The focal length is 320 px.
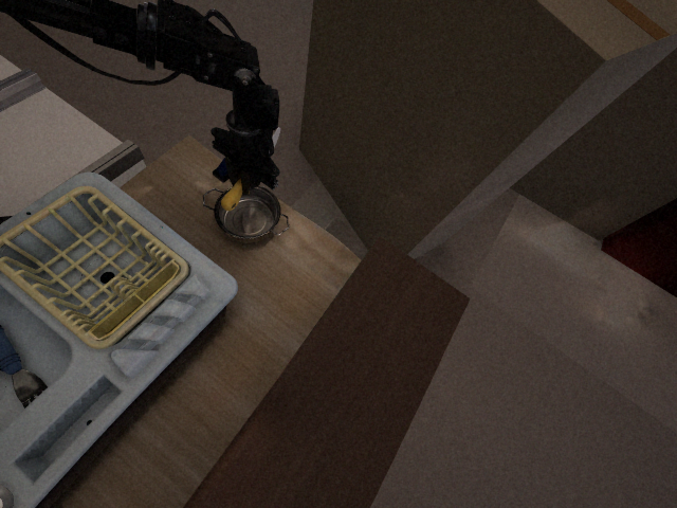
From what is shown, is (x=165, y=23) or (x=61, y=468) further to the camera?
(x=61, y=468)

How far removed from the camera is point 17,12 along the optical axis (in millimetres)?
230

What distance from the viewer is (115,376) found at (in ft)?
1.121

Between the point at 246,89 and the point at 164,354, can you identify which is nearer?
the point at 246,89

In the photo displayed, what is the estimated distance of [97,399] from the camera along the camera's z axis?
1.185 ft

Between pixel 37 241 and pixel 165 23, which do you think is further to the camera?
pixel 37 241

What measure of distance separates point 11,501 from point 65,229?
0.295m

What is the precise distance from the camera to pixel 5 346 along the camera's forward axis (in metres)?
0.373

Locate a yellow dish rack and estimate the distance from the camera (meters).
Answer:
(141,309), 0.368 meters

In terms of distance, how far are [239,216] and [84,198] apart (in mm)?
204

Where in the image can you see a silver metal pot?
(243, 225)

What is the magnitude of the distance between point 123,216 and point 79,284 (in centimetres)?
10.4

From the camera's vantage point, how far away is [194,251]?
0.413 meters

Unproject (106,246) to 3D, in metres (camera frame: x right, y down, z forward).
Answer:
(-0.321, -0.011, 0.447)

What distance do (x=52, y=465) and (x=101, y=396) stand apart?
0.232ft

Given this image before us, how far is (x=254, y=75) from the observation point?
0.984 feet

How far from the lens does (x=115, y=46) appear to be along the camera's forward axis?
25.9cm

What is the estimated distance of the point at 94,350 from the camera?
0.348 m

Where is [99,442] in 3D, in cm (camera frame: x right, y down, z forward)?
(-25.5, 20.2, 34.6)
